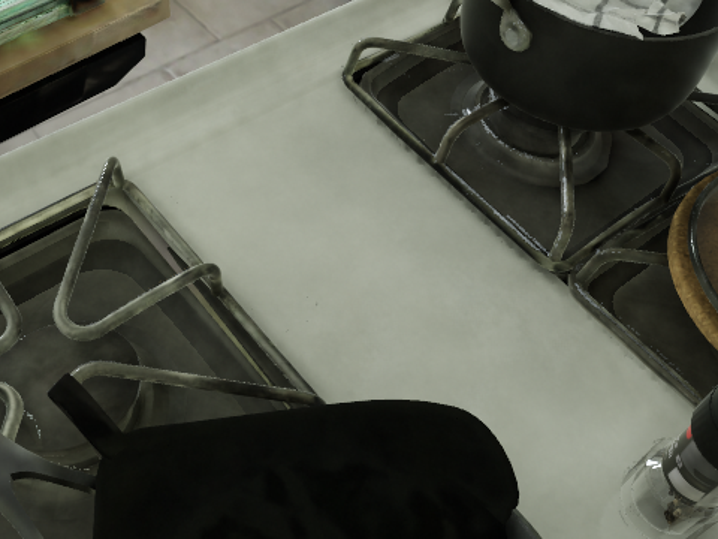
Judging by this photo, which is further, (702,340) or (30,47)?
(30,47)

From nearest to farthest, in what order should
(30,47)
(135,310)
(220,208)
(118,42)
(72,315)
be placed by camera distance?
1. (135,310)
2. (72,315)
3. (220,208)
4. (30,47)
5. (118,42)

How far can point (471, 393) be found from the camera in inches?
19.21

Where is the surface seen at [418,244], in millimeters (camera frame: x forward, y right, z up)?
(545, 37, 15)

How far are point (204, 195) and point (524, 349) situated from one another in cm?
21.9

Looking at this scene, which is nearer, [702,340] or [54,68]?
[702,340]

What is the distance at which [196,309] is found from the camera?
19.96 inches

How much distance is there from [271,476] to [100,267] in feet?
0.76

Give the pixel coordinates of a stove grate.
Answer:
(588, 270)

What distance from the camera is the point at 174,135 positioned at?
1.874ft

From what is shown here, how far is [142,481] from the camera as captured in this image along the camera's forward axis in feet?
1.10

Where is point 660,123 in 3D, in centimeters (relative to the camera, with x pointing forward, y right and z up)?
(66.5, 22.6, 11.0)

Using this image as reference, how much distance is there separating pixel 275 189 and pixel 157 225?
0.08m

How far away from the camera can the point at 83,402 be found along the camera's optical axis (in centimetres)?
32.6

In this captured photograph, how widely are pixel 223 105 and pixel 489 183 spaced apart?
0.629 feet

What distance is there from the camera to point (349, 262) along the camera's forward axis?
1.738 ft

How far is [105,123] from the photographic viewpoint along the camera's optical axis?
1.824ft

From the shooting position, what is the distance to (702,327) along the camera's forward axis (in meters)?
0.48
